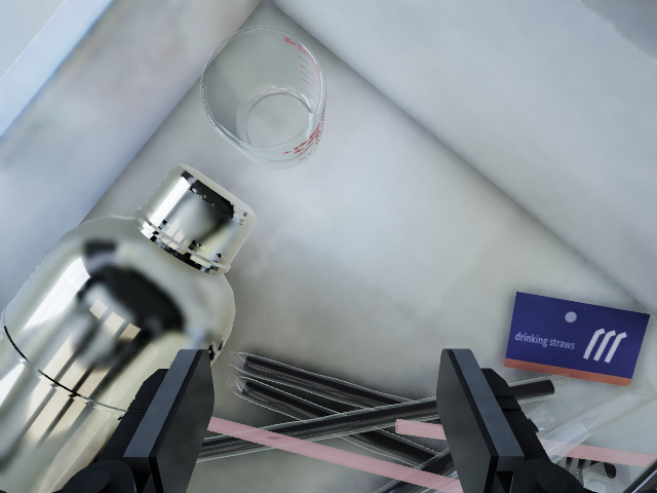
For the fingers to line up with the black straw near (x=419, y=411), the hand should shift 0.041 m right.
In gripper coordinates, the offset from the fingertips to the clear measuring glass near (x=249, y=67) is 0.031 m left, 0.079 m up and 0.091 m forward.
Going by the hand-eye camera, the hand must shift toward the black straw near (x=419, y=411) down.
